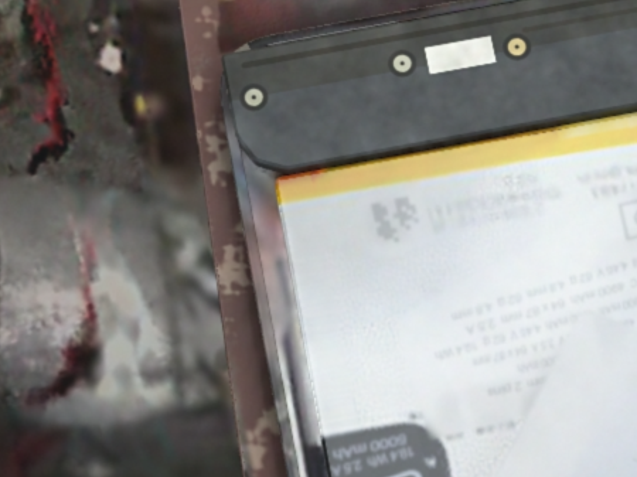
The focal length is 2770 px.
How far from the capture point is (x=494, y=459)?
1.210ft

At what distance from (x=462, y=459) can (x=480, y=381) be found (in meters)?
0.011

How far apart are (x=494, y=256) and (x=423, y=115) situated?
22 millimetres

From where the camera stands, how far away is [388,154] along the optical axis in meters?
0.381

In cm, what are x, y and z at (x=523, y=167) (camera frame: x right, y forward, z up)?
(2.8, 37.9, 1.0)

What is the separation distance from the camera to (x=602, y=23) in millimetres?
383

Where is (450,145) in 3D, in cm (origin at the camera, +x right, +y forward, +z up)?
(1.8, 38.3, 1.3)

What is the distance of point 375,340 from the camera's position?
14.69 inches

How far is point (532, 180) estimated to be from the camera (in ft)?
1.242

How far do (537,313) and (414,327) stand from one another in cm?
1.7

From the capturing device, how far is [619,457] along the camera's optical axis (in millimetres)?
369

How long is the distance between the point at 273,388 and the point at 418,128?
0.041m

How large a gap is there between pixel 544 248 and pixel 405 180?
2.1cm

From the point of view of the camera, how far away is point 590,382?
0.371 metres

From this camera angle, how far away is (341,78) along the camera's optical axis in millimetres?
382

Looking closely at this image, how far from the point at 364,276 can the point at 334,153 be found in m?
0.018

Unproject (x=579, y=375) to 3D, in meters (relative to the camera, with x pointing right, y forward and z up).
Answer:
(0.035, 0.372, -0.018)

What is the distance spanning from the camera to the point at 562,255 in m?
0.376
